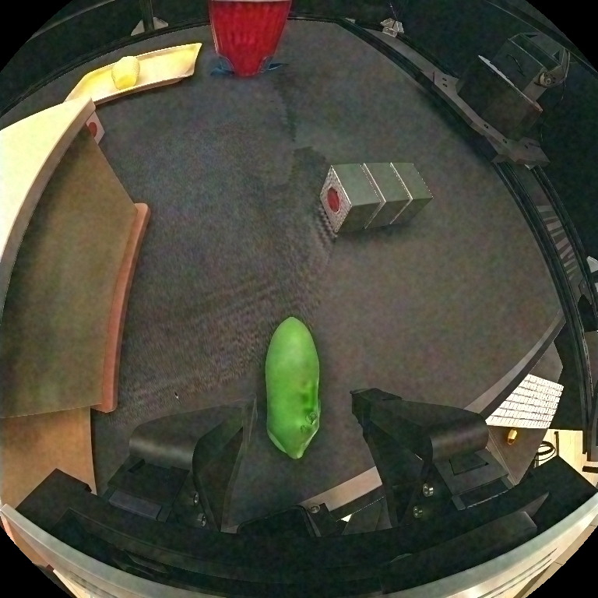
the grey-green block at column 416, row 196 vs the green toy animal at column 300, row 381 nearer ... green toy animal
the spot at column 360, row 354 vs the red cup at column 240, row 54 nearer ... spot at column 360, row 354
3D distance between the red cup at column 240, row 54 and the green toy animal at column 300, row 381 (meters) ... 0.328
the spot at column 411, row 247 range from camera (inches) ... 7.6
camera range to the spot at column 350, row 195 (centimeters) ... 15.0
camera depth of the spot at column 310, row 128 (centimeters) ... 21.3
